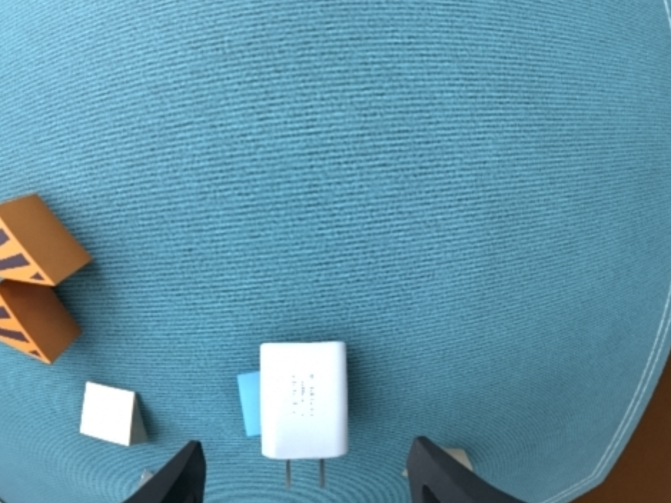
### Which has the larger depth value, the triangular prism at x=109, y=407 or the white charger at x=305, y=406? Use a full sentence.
Between the white charger at x=305, y=406 and the triangular prism at x=109, y=407, the one that lies farther from the camera is the triangular prism.

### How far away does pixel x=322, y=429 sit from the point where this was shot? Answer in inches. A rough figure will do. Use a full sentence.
Pixel x=322, y=429 is at a depth of 4in.

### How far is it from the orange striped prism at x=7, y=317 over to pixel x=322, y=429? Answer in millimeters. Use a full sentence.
The orange striped prism at x=7, y=317 and pixel x=322, y=429 are 131mm apart.

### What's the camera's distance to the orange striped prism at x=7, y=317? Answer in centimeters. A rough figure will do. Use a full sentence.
The orange striped prism at x=7, y=317 has a depth from the camera of 9cm.

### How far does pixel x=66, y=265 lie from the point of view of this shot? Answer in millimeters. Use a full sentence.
Pixel x=66, y=265 is at a depth of 102mm.

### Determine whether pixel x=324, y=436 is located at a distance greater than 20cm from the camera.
no

